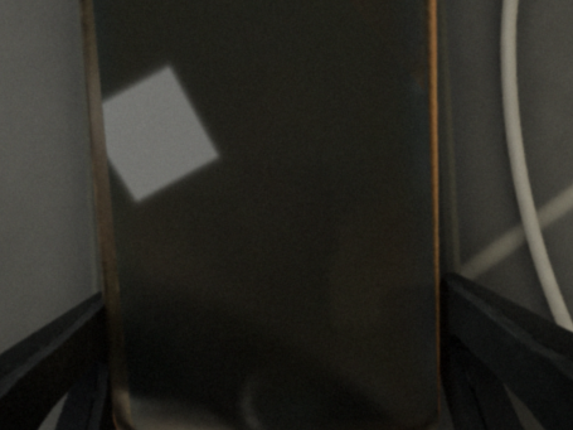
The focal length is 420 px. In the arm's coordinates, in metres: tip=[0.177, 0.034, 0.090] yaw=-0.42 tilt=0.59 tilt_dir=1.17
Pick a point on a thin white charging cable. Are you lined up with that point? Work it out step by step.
Thin white charging cable: at (509, 38)
Where the gripper would land: (276, 300)
Gap right in the image ≈ 0.063 m
Gap up in the image ≈ 0.063 m
Image right, in the arm's axes = (cos(yaw), sin(yaw)) = (cos(-0.42), sin(-0.42)) = (0.913, -0.408)
Image up, in the arm's axes = (-sin(yaw), cos(yaw)) = (0.408, 0.913)
Move = gap right × image right + gap up × image up = 0.063 × (0.913, -0.408) + 0.063 × (0.408, 0.913) = (0.083, 0.032) m
Goal = tip + move = (0.177, 0.034) + (0.083, 0.032) = (0.260, 0.066) m
Distance to move = √(0.083² + 0.032²) = 0.089 m
Lined up (within 0.02 m)? 0.089 ≥ 0.02, so no
